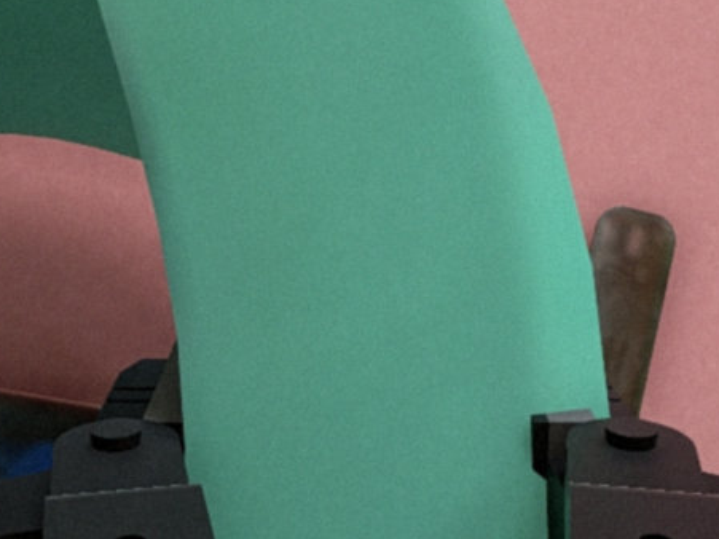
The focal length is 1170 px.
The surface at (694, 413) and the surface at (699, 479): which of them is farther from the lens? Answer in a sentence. Comparing the surface at (694, 413) with the surface at (699, 479), the object at greater depth is the surface at (694, 413).
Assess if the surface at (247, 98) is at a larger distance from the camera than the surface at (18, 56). no
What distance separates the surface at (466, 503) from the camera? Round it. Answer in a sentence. From where the picture was taken, the surface at (466, 503) is about 0.12 meters away.
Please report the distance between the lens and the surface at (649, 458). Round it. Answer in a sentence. Looking through the camera, the surface at (649, 458) is about 0.11 meters away.
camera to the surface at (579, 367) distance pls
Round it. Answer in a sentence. The camera depth at the surface at (579, 367) is 0.13 meters.
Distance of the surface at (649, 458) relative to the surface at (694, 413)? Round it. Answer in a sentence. distance from the surface at (694, 413) to the surface at (649, 458) is roughly 0.21 meters
